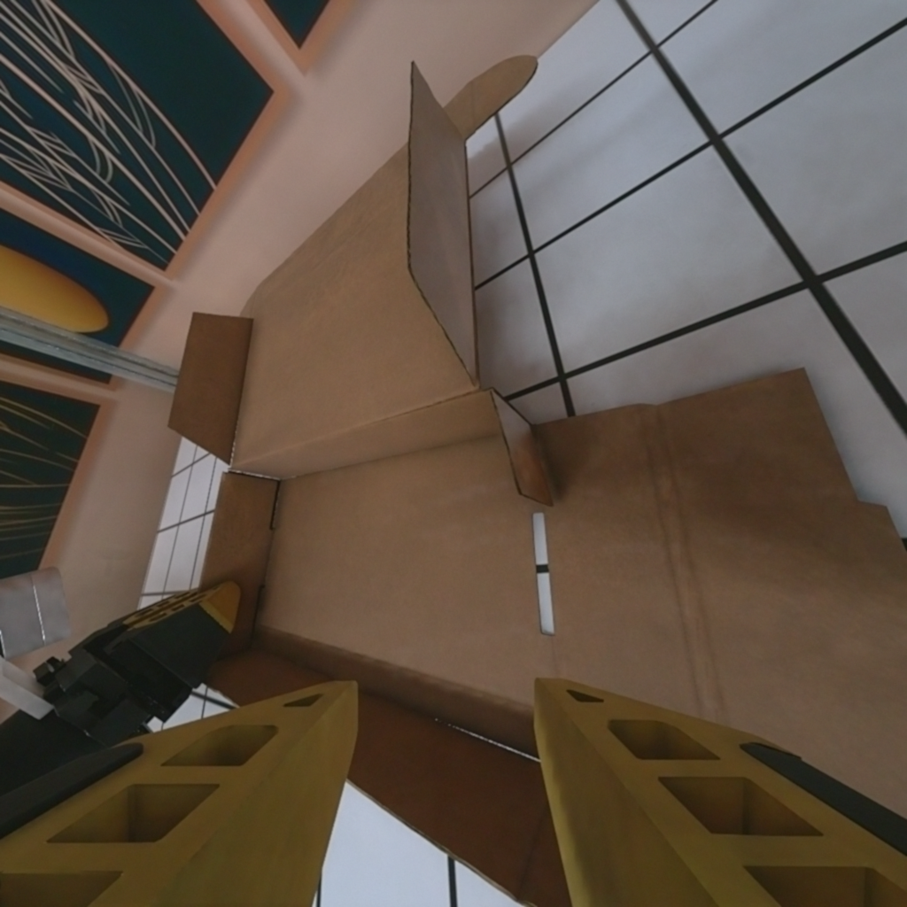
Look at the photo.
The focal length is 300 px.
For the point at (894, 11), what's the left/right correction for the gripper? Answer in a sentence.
The TCP must translate sideways to align with the point at (894, 11), by 18.9 centimetres to the right.
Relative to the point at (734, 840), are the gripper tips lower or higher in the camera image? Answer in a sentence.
The gripper tips are higher in the camera image.
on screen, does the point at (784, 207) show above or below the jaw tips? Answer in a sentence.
In the image, the point at (784, 207) is above the jaw tips.
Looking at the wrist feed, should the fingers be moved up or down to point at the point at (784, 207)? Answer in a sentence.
In the camera picture, the vertical way to aim at the point at (784, 207) is up.
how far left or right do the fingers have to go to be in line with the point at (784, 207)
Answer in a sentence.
The sideways correction needed to align the end effector with the point at (784, 207) is 14.7 centimetres to the right.
